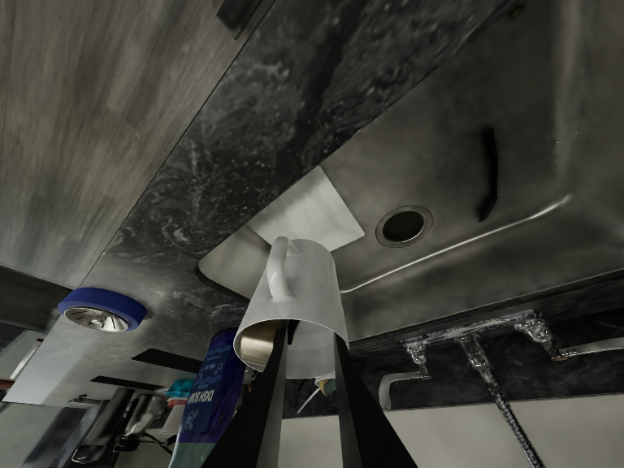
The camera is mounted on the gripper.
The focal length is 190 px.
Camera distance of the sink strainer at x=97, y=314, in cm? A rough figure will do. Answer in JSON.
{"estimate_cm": 32}
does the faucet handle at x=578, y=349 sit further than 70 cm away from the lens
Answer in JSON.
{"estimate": false}
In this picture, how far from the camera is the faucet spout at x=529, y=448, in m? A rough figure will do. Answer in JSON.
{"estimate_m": 0.26}
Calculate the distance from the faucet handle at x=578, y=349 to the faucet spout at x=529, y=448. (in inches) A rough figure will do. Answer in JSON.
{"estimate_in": 6}
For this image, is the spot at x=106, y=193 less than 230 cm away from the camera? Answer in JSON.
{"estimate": true}
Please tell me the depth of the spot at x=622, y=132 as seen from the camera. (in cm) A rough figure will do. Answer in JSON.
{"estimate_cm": 22}
